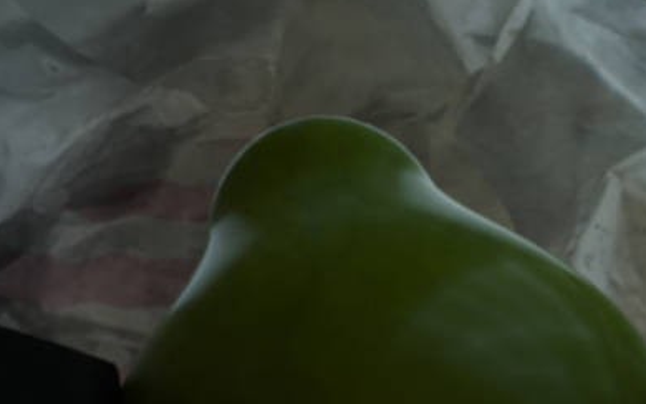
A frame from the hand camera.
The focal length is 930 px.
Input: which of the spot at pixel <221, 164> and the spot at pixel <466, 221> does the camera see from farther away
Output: The spot at pixel <221, 164>
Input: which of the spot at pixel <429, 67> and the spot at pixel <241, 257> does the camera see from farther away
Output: The spot at pixel <429, 67>
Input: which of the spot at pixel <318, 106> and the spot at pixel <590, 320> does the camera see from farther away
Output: The spot at pixel <318, 106>
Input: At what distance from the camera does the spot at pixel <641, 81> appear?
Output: 21.8 centimetres
